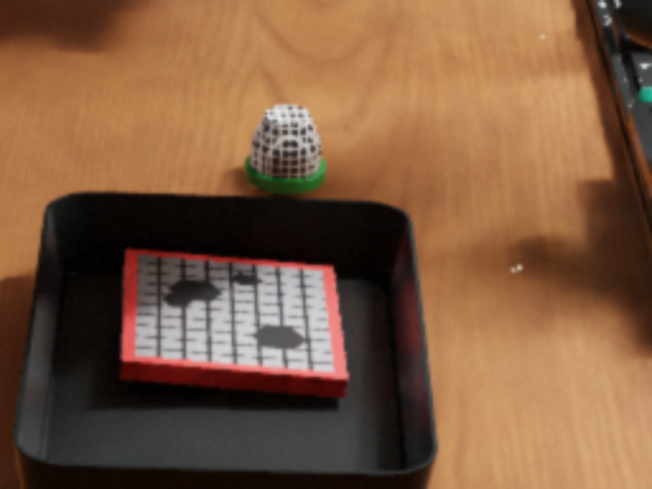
- Okay, the point at column 314, row 444 versus the point at column 587, row 202: which one's closer to the camera?
(a) the point at column 587, row 202 (b) the point at column 314, row 444
- (b) the point at column 314, row 444
- Tell me which of the red-edged grid tile located at column 171, row 322 and the point at column 261, row 16 sits nearer to the lens.
(a) the red-edged grid tile located at column 171, row 322 (b) the point at column 261, row 16
- (a) the red-edged grid tile located at column 171, row 322
- Tell me which of the point at column 240, row 477 and the point at column 238, row 182 sits nearer to the lens.
(a) the point at column 238, row 182 (b) the point at column 240, row 477
- (b) the point at column 240, row 477
- Guess how far the thimble located at column 299, row 161 is from the lens.
(a) 3.6 metres (b) 2.3 metres (c) 1.5 metres (d) 5.6 metres
- (c) 1.5 metres
- Quick one: depth of the point at column 110, row 278?
(a) 0.7 metres (b) 1.4 metres
- (b) 1.4 metres
- Report the depth value at the point at column 47, row 340.
(a) 0.3 metres (b) 0.6 metres (c) 2.8 metres (d) 1.3 metres
- (d) 1.3 metres
